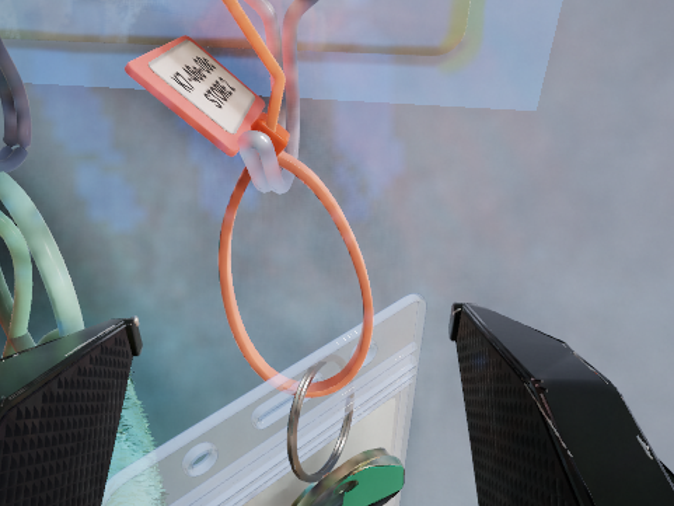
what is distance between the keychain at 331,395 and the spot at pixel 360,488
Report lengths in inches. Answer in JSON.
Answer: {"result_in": 0.8}
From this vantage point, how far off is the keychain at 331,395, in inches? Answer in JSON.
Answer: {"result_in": 4.1}
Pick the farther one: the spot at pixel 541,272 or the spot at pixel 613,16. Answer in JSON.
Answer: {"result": "spot at pixel 541,272"}
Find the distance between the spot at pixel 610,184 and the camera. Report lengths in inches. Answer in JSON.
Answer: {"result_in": 3.6}
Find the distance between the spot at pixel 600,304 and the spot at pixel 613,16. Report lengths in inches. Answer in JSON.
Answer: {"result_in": 2.1}
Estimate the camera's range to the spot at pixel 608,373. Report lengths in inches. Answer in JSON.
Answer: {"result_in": 4.7}
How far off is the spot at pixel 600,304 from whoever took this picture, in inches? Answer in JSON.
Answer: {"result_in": 4.3}
